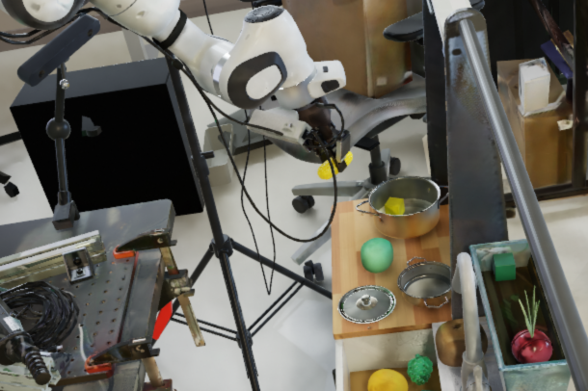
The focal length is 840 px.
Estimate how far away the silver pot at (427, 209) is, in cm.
160.1
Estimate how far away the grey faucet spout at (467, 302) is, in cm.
121.3
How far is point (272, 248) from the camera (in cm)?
262.5
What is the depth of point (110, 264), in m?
1.409
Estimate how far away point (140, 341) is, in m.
1.185
